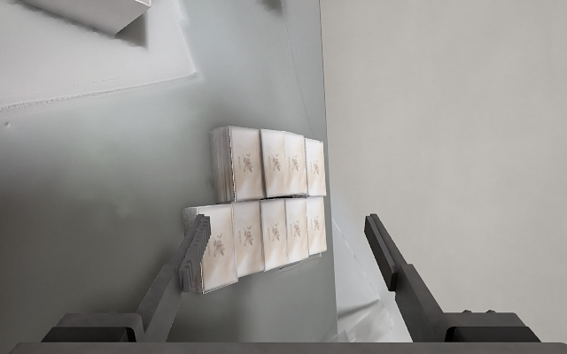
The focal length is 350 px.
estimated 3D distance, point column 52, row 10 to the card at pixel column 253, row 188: 26.3 centimetres
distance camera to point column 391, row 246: 17.6 centimetres
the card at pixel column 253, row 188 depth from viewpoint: 43.9 centimetres
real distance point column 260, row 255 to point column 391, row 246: 28.7 centimetres
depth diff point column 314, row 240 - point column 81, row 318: 43.0 centimetres
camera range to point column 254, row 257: 43.3 centimetres
